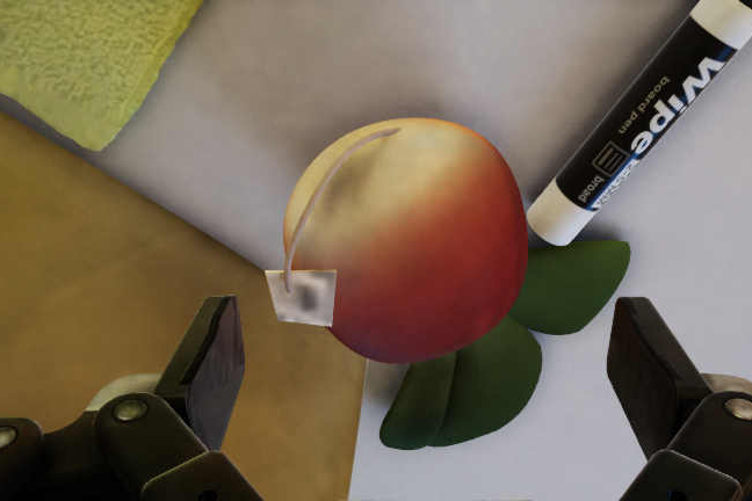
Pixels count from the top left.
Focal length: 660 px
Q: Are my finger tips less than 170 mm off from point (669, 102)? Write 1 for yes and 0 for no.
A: 1
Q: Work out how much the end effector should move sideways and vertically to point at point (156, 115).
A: left: 91 mm, then up: 26 mm
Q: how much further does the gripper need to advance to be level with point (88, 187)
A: 77 mm
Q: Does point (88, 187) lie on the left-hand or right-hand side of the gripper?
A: left
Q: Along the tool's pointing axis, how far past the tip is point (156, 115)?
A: 82 mm
